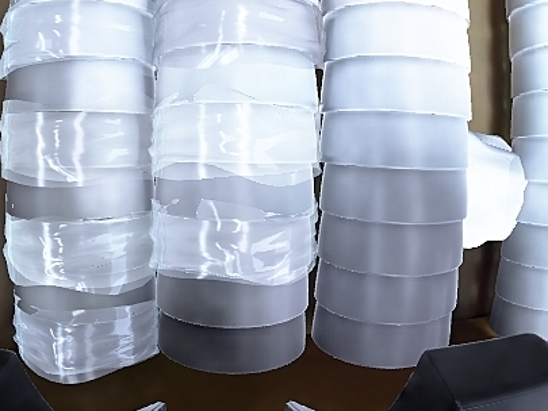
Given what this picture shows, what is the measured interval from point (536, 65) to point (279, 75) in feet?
0.765

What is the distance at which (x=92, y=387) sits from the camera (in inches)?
11.62

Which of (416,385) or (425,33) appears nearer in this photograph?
(416,385)

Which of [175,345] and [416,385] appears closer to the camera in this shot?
[416,385]

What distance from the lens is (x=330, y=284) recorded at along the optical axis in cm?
32.0

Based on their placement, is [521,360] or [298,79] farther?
[298,79]

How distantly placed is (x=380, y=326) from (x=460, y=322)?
0.184 metres

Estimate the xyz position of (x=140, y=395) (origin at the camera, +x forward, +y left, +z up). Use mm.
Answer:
(294, 95, -141)

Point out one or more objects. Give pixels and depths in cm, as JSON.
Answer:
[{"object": "plastic-wrapped cylinder", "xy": [68, 19], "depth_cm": 22.9}]

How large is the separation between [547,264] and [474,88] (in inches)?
6.99

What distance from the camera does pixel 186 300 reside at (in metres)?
0.283

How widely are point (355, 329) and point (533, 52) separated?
27.3 centimetres

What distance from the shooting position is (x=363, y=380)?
337 mm

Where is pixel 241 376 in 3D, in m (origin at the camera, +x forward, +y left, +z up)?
(0.334, 0.023, -0.136)

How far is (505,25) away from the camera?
0.385 m

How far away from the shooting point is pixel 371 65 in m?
0.272

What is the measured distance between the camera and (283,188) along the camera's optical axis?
275 millimetres

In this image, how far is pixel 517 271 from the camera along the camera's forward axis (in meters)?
0.359
